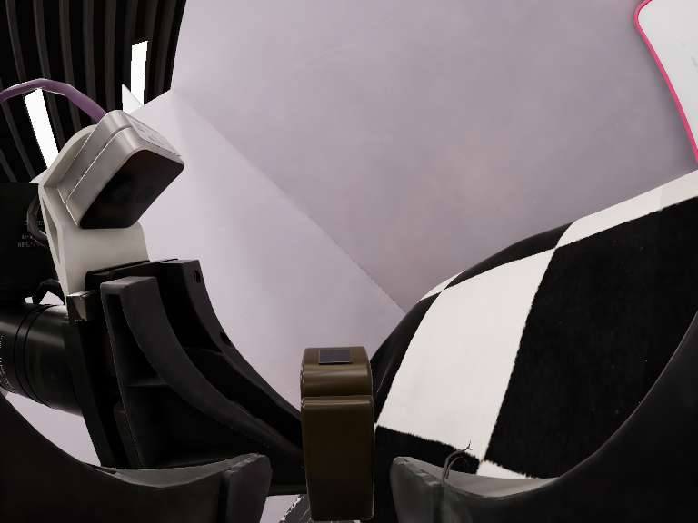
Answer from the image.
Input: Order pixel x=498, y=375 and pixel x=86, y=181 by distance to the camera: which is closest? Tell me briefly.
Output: Pixel x=86, y=181 is closer.
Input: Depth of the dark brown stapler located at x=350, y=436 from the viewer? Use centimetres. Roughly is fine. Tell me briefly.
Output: It's roughly 10 centimetres from the lens.
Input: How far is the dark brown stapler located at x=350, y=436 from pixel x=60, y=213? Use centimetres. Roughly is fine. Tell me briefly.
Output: Around 13 centimetres, point to point.
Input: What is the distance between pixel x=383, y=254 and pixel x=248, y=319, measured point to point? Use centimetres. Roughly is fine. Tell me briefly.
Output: Somewhere around 34 centimetres.
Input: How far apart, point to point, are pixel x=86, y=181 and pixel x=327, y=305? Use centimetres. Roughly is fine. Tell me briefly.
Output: I get 70 centimetres.
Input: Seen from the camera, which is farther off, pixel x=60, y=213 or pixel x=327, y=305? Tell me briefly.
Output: The more distant is pixel x=327, y=305.
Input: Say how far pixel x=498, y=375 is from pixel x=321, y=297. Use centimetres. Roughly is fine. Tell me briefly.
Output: Approximately 62 centimetres.
